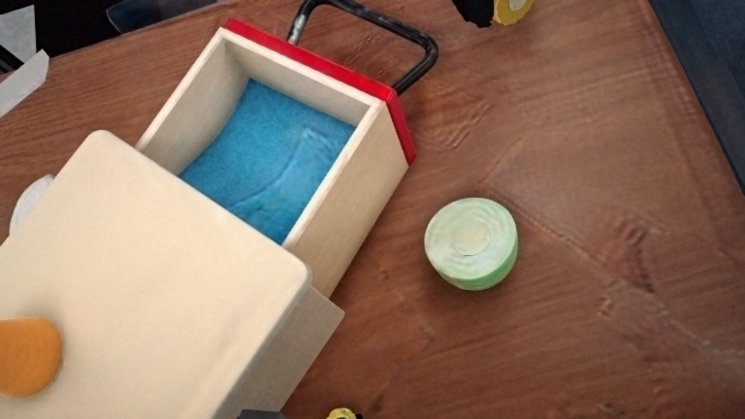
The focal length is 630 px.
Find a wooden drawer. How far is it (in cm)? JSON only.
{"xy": [226, 63], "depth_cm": 36.5}
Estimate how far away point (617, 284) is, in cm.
35.2
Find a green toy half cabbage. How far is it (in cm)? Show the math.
Pixel: (471, 259)
Opposite edges: (424, 243), (517, 243)
Span in pixels = 517 - 424 = 93 px
Physical span: about 5.1 cm
Distance from the camera = focal length * physical span / span in pixels = 630 * 5.1 / 93 = 34.5 cm
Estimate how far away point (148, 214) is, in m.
0.305
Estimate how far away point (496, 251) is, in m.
0.333
